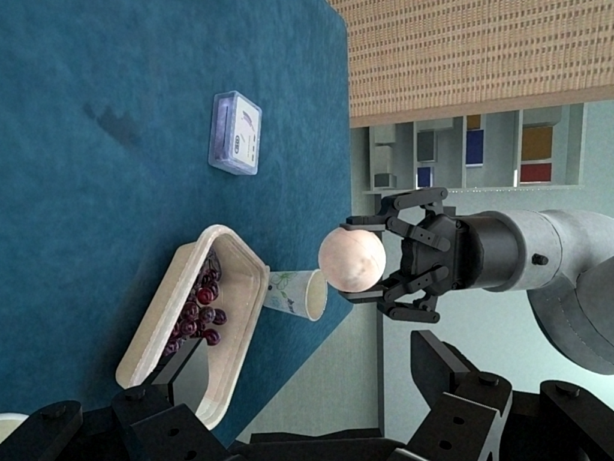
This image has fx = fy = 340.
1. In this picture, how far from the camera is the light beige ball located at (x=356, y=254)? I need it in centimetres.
That's 28.7 cm.
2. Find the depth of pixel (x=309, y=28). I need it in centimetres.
About 62.5 cm.
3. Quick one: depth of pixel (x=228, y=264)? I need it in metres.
Around 0.396 m.
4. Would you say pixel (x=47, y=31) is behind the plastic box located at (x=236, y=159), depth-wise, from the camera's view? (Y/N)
N
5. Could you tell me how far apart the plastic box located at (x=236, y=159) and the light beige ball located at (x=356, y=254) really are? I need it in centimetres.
Approximately 19.4 cm.
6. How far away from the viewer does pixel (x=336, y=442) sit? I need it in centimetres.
Roughly 7.6 cm.
